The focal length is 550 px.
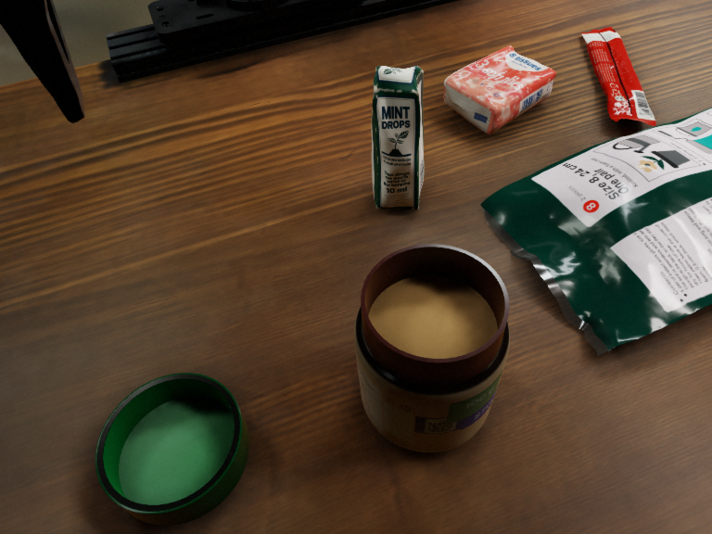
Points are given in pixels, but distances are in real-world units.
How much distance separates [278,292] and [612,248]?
7.73 inches

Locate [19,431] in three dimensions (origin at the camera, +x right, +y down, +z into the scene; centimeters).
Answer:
(-17.3, 8.5, 28.1)

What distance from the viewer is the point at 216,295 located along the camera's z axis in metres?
0.33

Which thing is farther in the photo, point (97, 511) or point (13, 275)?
point (13, 275)

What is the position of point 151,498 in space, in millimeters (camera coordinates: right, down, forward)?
(-95, 107, 253)

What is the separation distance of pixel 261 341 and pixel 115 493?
0.10 metres

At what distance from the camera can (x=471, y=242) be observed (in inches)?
13.75

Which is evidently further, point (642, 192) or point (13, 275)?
point (13, 275)

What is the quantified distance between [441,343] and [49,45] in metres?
0.17

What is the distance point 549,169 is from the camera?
14.53 inches

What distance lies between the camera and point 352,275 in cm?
33.6

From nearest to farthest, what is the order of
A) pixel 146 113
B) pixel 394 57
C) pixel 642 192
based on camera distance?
pixel 642 192, pixel 146 113, pixel 394 57

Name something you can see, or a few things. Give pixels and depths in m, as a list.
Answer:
- red packet [625, 83]: 0.434 m
- tissue packet [487, 97]: 0.402 m
- jar [435, 403]: 0.217 m

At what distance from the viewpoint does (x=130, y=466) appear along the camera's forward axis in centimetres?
26.3

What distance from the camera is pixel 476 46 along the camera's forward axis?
0.50 m

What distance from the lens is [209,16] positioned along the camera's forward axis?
19.51 inches

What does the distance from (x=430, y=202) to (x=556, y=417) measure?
165mm

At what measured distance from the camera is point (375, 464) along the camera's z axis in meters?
0.26
